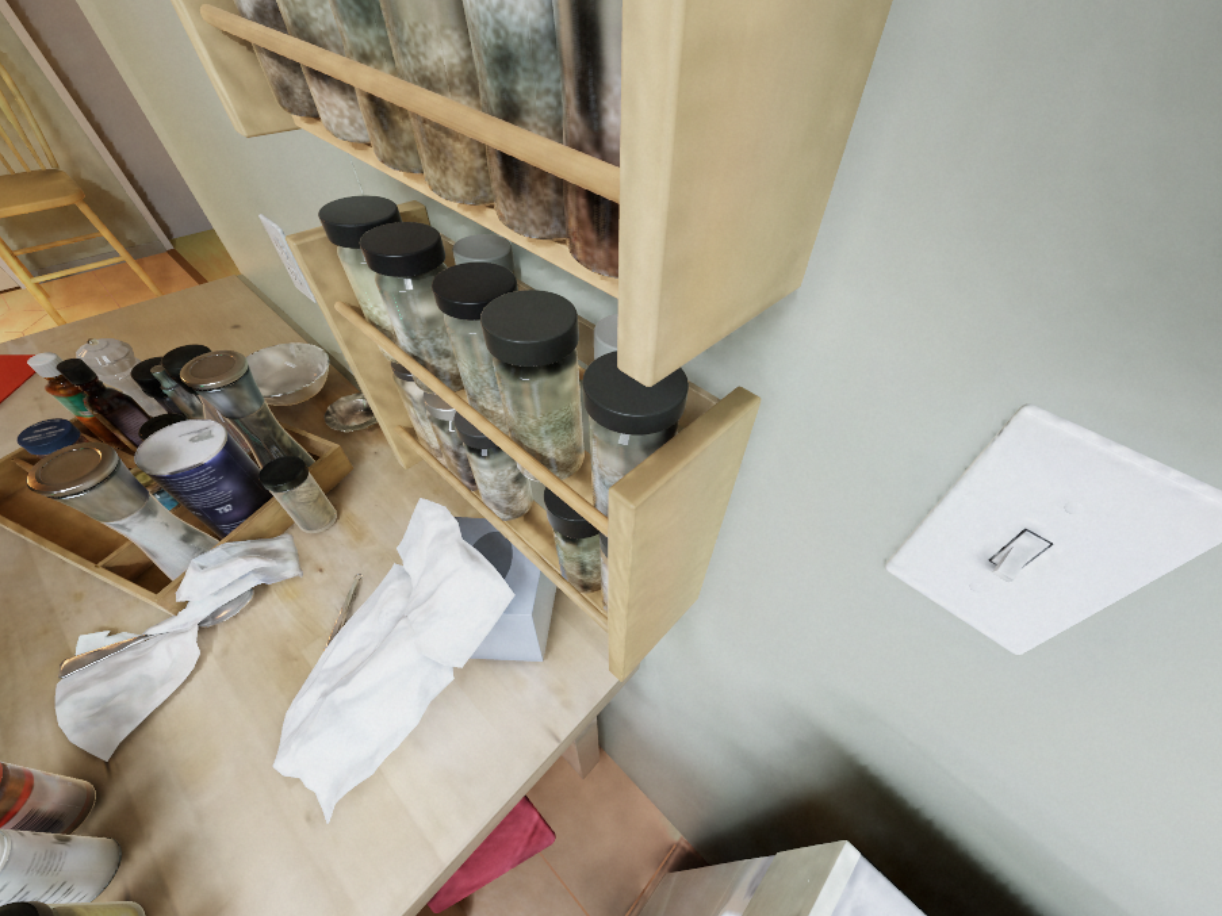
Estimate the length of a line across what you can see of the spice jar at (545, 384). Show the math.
Actual span ≈ 4.3 cm
Edge pixels: (498, 387), (578, 383)
Apparent span = √((578 − 498)² + (387 − 383)²) = 80 px
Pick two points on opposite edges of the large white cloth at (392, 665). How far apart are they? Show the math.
Actual span ≈ 27.1 cm
Edge pixels: (313, 791), (469, 543)
Apparent span = √((469 − 313)² + (791 − 543)²) = 293 px
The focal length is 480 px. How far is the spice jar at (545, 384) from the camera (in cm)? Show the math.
Depth = focal length × actual span / apparent span = 480 × 4.3 / 80 = 25.8 cm
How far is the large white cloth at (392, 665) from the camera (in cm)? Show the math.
Depth = focal length × actual span / apparent span = 480 × 27.1 / 293 = 44.4 cm
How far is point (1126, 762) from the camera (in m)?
0.222
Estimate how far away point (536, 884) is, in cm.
113.1
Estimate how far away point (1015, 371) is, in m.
0.166
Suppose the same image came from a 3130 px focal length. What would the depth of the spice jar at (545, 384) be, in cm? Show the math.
Depth = focal length × actual span / apparent span = 3130 × 4.3 / 80 = 168.2 cm
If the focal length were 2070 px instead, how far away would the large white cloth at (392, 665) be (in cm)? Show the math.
Depth = focal length × actual span / apparent span = 2070 × 27.1 / 293 = 191.5 cm
